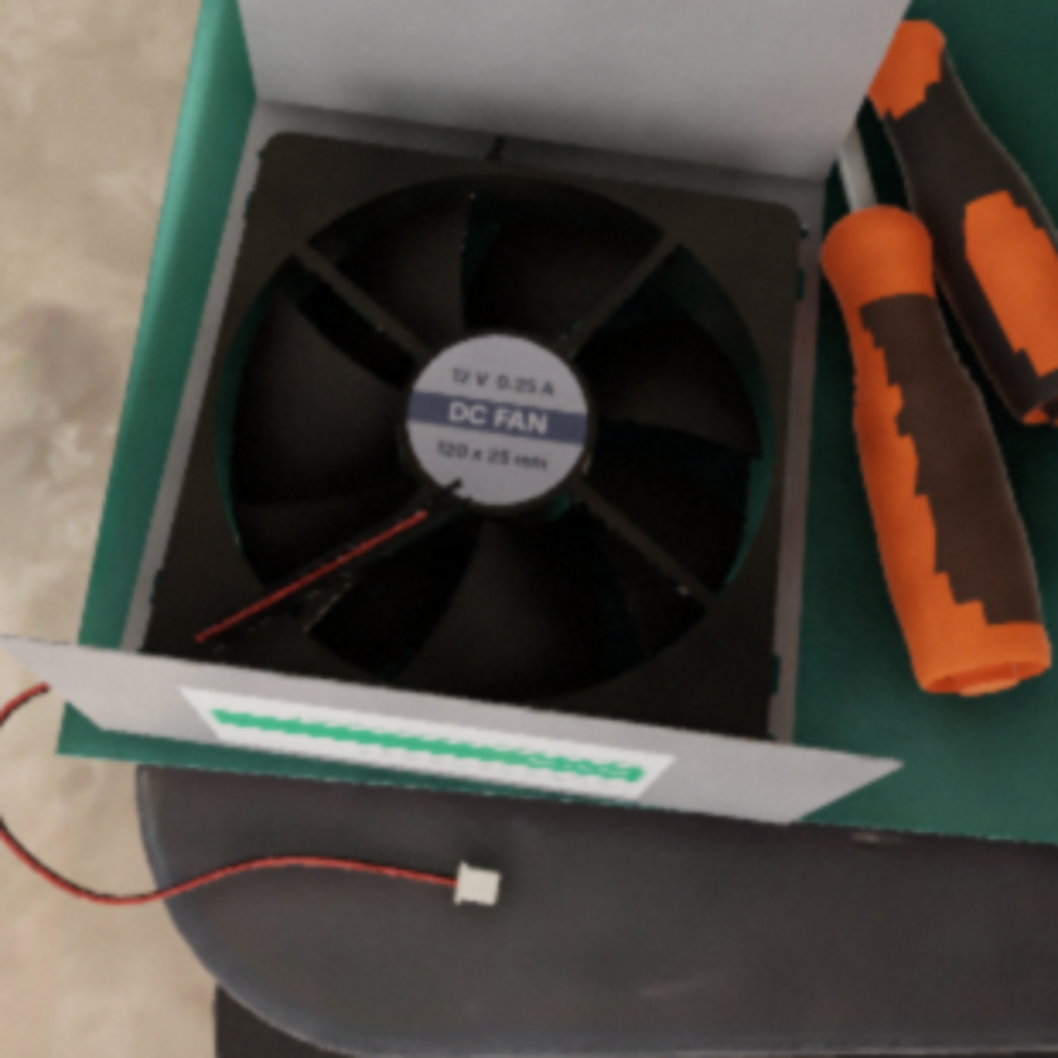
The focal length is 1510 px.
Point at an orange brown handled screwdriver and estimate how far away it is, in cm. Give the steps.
Pixel: (906, 418)
Opposite edges: (854, 423), (978, 392)
Span in the image = sqrt((978 - 854)^2 + (423 - 392)^2) = 128 px
Actual span: about 2.7 cm
Depth = focal length * actual span / span in the image = 1510 * 2.7 / 128 = 31.9 cm
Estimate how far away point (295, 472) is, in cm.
32.1
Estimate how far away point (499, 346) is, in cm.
31.8
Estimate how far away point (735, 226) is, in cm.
33.4
